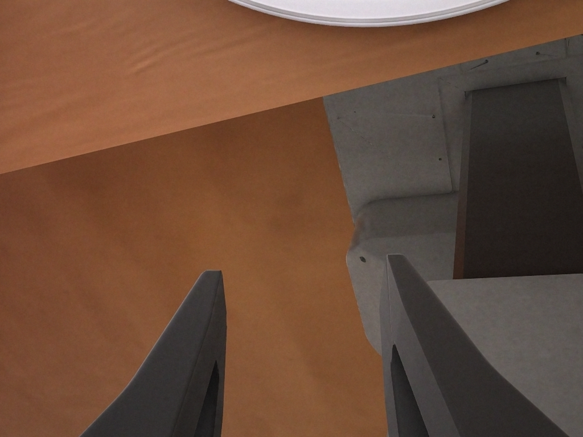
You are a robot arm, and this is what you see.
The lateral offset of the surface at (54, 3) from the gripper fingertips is 10 centimetres to the left.
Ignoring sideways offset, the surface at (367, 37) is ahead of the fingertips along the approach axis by 15 centimetres.
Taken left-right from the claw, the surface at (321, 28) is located 1 centimetre to the right.
